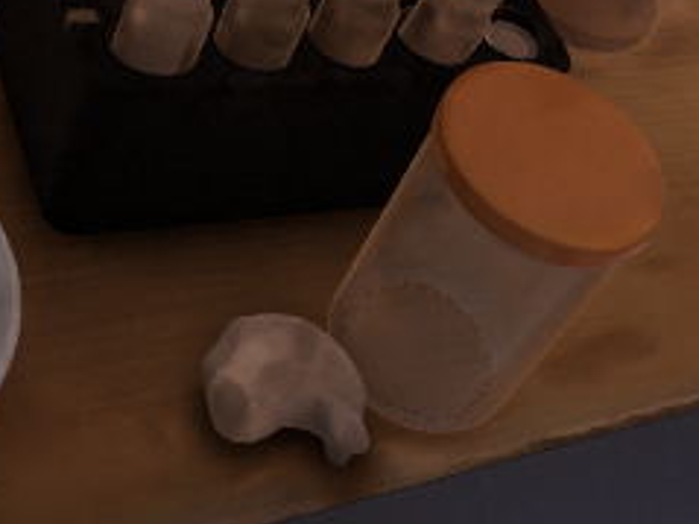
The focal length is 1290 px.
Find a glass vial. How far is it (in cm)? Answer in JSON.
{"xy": [437, 21], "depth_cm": 50.1}
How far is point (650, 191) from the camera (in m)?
0.448
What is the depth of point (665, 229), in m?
0.641
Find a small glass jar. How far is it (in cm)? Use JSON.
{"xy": [431, 264], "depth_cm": 44.2}
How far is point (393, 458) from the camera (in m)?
0.490
